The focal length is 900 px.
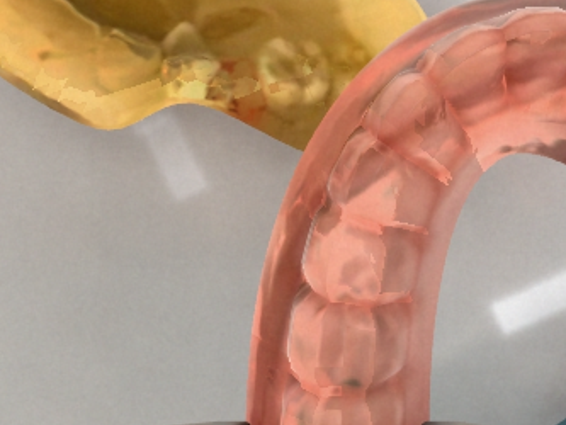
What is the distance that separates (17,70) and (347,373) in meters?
0.08

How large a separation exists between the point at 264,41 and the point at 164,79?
0.02m

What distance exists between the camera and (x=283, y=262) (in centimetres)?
8.7

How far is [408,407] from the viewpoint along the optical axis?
0.284 ft

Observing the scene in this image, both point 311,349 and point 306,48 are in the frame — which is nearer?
point 311,349

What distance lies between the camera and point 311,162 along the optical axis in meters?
0.09

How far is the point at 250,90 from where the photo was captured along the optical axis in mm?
139

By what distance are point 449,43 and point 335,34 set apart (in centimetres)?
7.3

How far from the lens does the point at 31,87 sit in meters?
0.14

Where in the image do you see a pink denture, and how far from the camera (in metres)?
(367, 310), 0.078 metres

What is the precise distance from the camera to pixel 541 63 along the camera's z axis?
75mm

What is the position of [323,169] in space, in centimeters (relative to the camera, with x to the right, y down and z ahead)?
(0.4, -0.4, 8.5)

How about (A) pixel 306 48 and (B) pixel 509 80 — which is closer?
(B) pixel 509 80

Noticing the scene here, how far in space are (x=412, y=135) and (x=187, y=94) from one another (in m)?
0.07

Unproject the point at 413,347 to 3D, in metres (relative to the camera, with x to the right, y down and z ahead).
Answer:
(0.013, 0.013, 0.086)

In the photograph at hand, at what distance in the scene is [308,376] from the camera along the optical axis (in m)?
0.08

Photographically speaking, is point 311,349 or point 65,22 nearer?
point 311,349

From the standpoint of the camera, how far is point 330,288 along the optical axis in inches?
3.03
